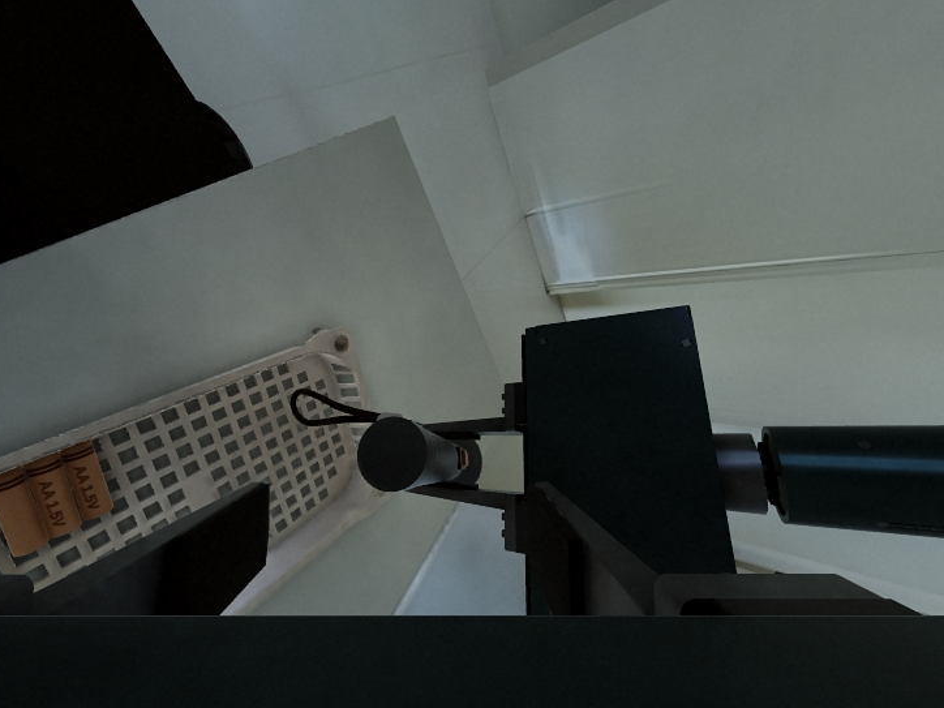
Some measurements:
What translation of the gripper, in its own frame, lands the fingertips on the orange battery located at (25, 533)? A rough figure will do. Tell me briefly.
Estimate: 21cm left, 4cm down and 9cm forward.
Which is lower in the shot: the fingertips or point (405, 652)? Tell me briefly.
Point (405, 652) is lower in the shot.
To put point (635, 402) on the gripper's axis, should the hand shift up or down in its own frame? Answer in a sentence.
To aim directly at point (635, 402), the end effector must shift, in its own frame, up.
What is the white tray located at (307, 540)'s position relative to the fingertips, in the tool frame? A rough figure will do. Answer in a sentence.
Move the gripper 10cm left, 10cm down and 22cm forward.
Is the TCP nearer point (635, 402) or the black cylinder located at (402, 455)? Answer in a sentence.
The black cylinder located at (402, 455) is nearer.
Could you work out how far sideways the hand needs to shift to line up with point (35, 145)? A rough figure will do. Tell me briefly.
32cm left, roughly.
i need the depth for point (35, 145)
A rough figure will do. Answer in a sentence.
It's roughly 32cm from the lens.
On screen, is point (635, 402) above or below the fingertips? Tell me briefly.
In the camera image, point (635, 402) is above the fingertips.
